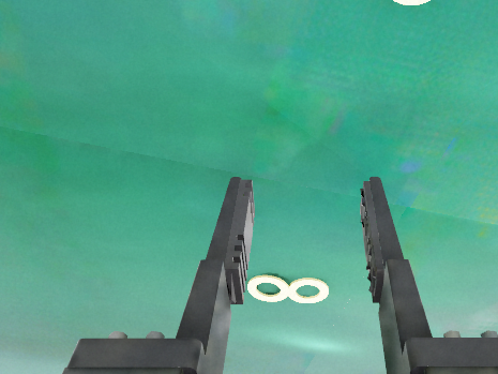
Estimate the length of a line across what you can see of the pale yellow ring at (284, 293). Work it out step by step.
True span ≈ 2.3 cm
Opposite edges: (247, 288), (288, 288)
Span in the image = 288 − 247 = 41 px
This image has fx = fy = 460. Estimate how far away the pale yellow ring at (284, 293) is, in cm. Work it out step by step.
Distance = focal length × true span ÷ span in the image = 460 × 2.3 ÷ 41 = 25.8 cm
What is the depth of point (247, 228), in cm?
14.2
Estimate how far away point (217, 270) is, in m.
0.117
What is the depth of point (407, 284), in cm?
11.3
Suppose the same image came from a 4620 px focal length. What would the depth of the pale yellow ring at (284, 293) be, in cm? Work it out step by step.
Distance = focal length × true span ÷ span in the image = 4620 × 2.3 ÷ 41 = 259.2 cm
